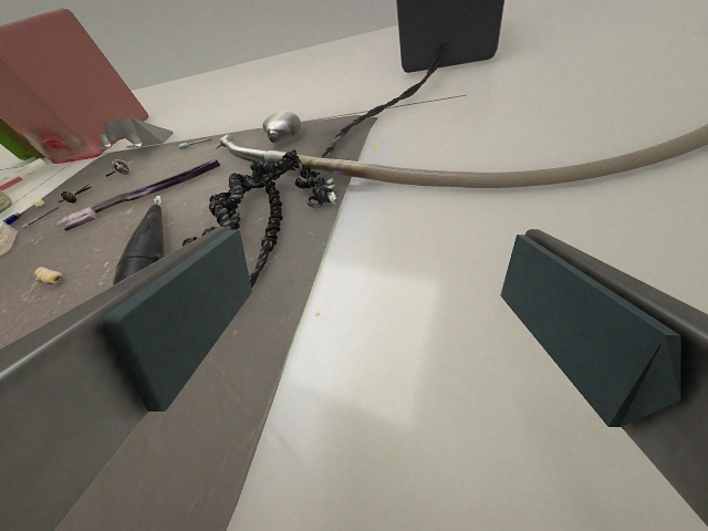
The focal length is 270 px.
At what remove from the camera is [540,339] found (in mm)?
65

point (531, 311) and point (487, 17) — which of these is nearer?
point (531, 311)

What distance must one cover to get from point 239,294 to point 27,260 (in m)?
0.391

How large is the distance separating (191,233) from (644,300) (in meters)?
0.292

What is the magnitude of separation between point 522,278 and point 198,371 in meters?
0.174

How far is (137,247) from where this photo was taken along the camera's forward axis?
21.1 centimetres

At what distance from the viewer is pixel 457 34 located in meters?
0.328

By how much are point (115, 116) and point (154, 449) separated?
0.608 m

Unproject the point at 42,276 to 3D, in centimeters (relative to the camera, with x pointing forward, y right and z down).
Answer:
(25.1, -28.8, 1.0)

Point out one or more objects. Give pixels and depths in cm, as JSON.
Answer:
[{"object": "purple toothbrush", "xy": [139, 193], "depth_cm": 32.0}, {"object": "metal clip holder", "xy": [138, 128], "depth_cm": 41.2}, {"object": "black coiled cord", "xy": [318, 186], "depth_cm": 22.8}]

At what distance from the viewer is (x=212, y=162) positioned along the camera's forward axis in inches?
12.72

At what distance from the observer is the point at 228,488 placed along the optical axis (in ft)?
0.396

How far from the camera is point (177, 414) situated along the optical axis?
148mm

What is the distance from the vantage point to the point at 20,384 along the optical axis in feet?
0.103

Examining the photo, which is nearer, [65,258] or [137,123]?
[65,258]

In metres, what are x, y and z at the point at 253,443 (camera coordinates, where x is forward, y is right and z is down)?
(0.130, -0.048, 0.085)

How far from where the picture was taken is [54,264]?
277 millimetres

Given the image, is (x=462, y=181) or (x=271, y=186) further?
(x=271, y=186)
